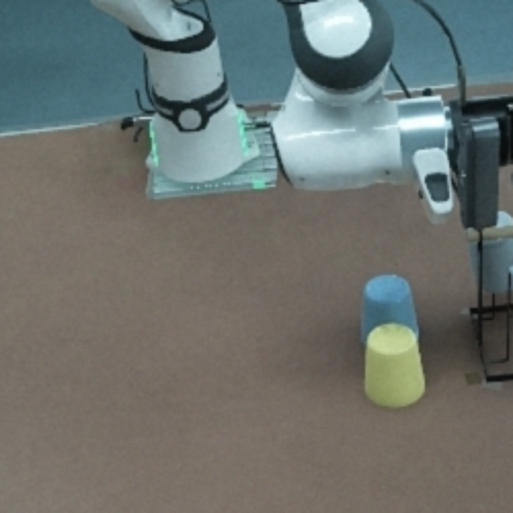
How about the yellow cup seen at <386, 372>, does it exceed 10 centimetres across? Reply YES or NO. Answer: NO.
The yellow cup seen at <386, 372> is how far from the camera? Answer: Around 135 centimetres.
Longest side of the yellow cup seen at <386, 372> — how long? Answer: Around 10 centimetres.
